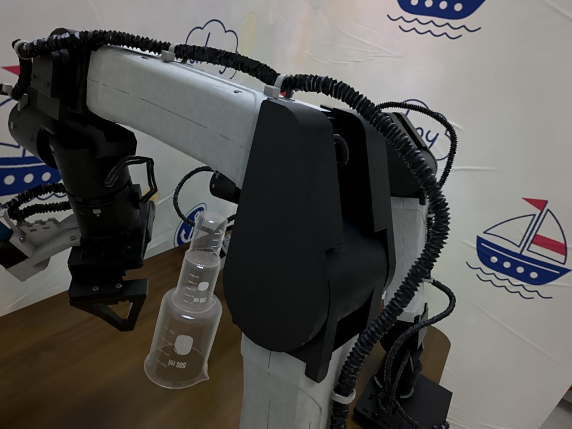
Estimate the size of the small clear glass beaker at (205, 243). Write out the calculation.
Real size: about 7.6 cm
Edge pixels: (201, 266), (211, 210)
Size in pixels = sqrt((211 - 201)^2 + (266 - 210)^2) = 57 px
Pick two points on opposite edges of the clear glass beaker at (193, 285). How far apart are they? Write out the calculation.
Real size: about 5.1 cm
Edge pixels: (177, 282), (214, 289)
Size in pixels = sqrt((214 - 177)^2 + (289 - 282)^2) = 38 px
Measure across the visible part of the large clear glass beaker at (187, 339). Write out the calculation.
Real size: about 8.4 cm
Edge pixels: (154, 333), (212, 345)
Size in pixels = sqrt((212 - 154)^2 + (345 - 333)^2) = 59 px
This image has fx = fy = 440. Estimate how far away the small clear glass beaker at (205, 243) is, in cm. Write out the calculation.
Distance = focal length * real size / size in pixels = 440 * 7.6 / 57 = 58.7 cm
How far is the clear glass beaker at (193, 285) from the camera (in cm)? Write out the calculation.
Distance = focal length * real size / size in pixels = 440 * 5.1 / 38 = 59.1 cm
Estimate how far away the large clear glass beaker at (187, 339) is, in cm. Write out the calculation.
Distance = focal length * real size / size in pixels = 440 * 8.4 / 59 = 62.6 cm
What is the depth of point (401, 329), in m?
0.688
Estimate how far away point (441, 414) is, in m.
0.740
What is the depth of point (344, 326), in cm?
27.5
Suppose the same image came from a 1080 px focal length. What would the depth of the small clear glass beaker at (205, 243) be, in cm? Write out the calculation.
Distance = focal length * real size / size in pixels = 1080 * 7.6 / 57 = 144.0 cm
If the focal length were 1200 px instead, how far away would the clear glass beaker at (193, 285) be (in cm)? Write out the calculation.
Distance = focal length * real size / size in pixels = 1200 * 5.1 / 38 = 161.1 cm
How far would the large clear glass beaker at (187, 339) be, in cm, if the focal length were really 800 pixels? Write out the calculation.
Distance = focal length * real size / size in pixels = 800 * 8.4 / 59 = 113.9 cm
